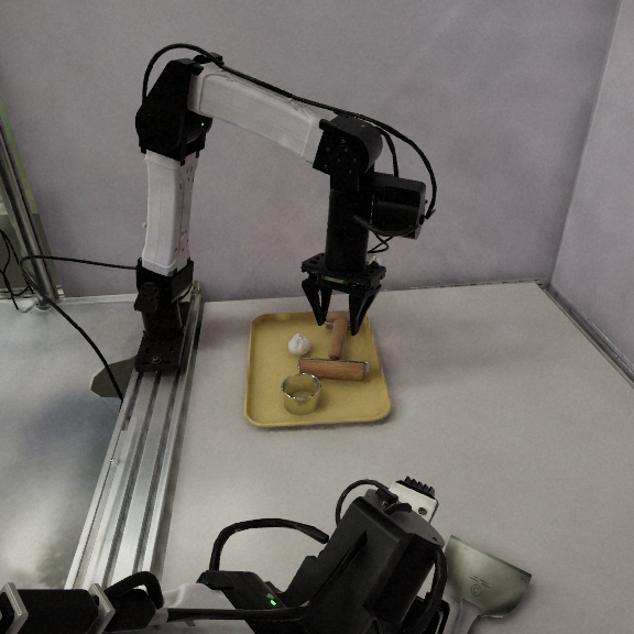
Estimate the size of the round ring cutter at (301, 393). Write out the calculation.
Physical size ~ 5.6 cm
Edge pixels: (283, 397), (320, 391)
Apparent size = sqrt((320 - 283)**2 + (397 - 391)**2) = 37 px
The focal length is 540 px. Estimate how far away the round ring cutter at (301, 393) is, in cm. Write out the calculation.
Distance = focal length * physical size / apparent size = 540 * 5.6 / 37 = 81.7 cm
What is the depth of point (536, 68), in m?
0.946
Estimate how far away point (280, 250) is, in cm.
107.9
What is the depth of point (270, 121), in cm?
65.4
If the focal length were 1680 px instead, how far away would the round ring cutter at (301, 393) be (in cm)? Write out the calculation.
Distance = focal length * physical size / apparent size = 1680 * 5.6 / 37 = 254.3 cm
